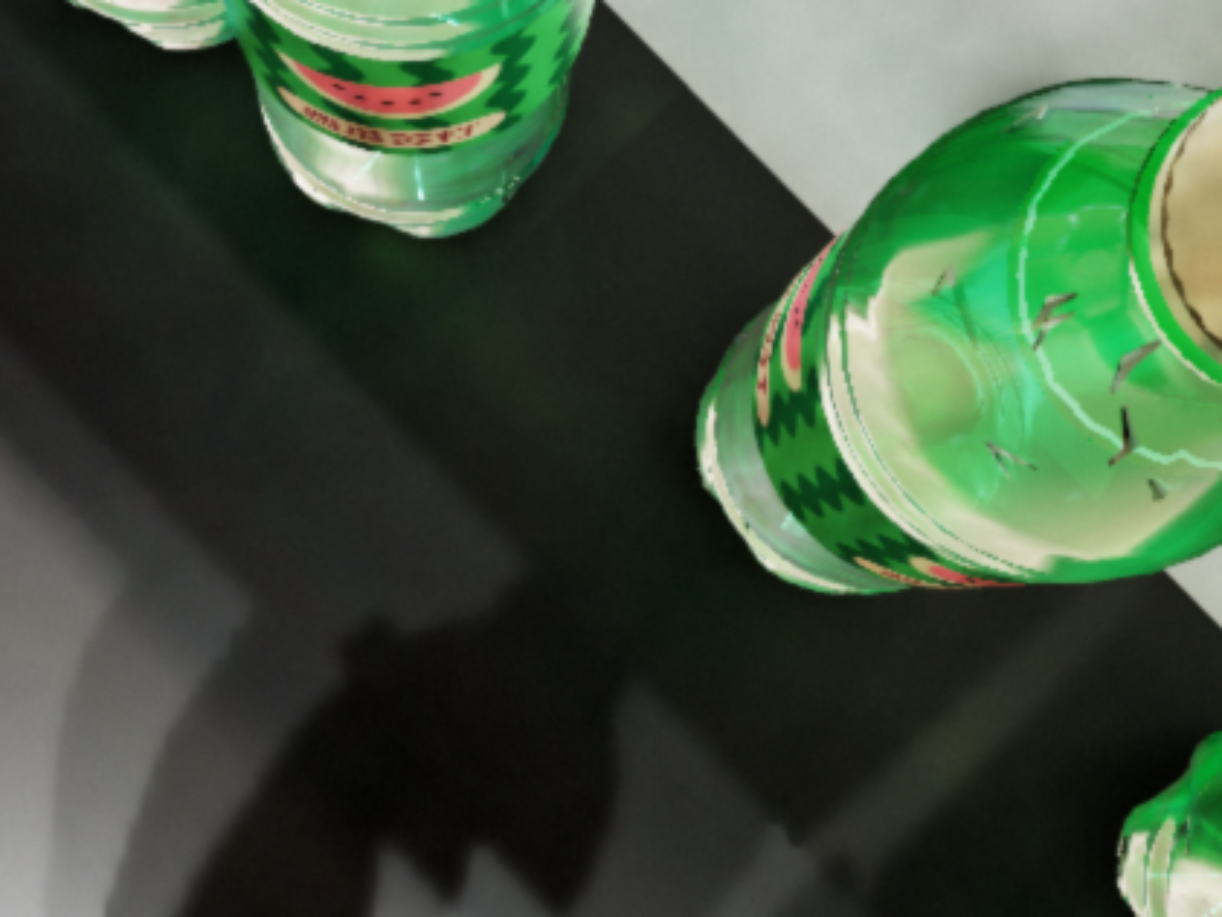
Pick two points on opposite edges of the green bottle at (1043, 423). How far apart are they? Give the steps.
Real size ~ 5.6 cm
Edges: (914, 159), (1118, 577)
Apparent size = sqrt((1118 - 914)**2 + (577 - 159)**2) = 465 px
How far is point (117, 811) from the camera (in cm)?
38.8
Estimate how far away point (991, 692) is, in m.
0.39
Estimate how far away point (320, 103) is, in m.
0.29
